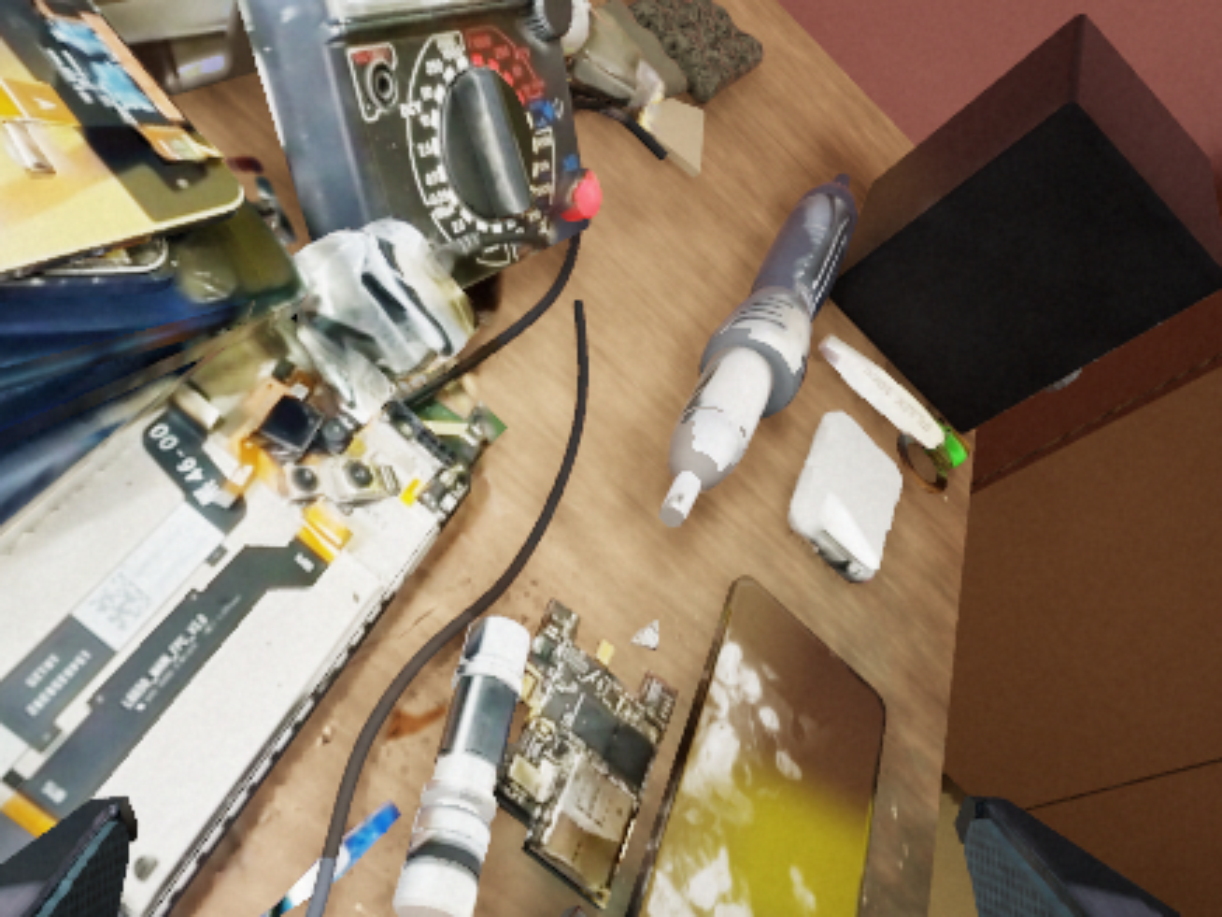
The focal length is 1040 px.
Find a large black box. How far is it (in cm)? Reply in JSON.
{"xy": [968, 259], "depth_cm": 42.4}
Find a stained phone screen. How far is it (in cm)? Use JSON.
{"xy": [738, 789], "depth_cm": 29.0}
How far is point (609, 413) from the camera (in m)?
0.34
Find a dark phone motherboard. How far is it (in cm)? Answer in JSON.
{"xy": [559, 769], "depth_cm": 25.7}
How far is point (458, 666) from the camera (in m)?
0.26
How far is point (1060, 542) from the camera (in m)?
1.24
